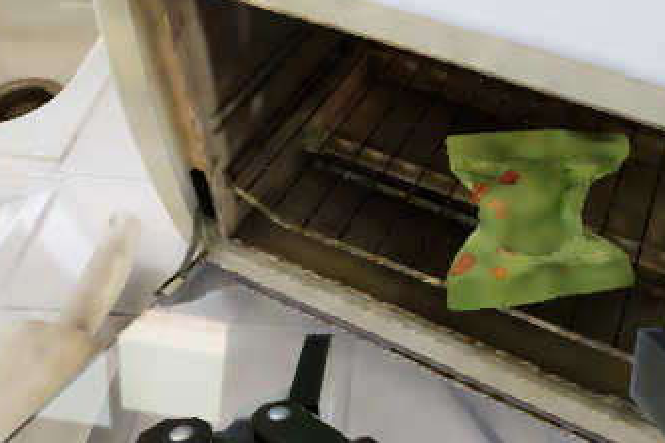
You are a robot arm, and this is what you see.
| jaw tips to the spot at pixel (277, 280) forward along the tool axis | 5.2 inches |
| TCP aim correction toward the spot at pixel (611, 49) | right: 1.3 inches and up: 3.3 inches |
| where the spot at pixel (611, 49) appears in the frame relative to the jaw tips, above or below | above |
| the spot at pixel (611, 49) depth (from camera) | 5.9 inches |
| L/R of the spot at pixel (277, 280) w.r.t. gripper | left |
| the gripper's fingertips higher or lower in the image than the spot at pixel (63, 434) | higher |
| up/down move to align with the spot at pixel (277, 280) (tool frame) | down: 1.1 inches |
